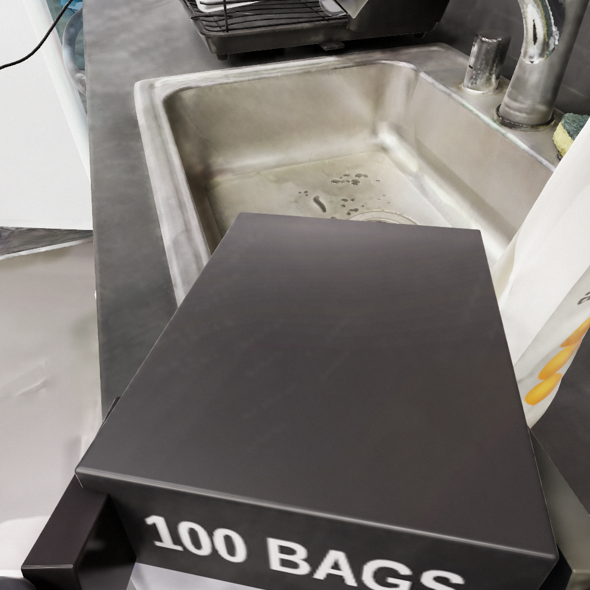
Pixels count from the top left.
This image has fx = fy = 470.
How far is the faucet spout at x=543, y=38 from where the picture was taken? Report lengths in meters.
The camera is 0.473m from the faucet spout at x=543, y=38.
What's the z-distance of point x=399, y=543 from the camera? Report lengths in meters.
That's 0.064m.
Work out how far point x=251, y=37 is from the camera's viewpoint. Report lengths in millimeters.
Estimated at 646mm.
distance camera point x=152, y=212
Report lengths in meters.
Looks like 0.433m.
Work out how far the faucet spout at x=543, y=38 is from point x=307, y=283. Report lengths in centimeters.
~51.3cm
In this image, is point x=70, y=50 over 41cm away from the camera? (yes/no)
Yes.
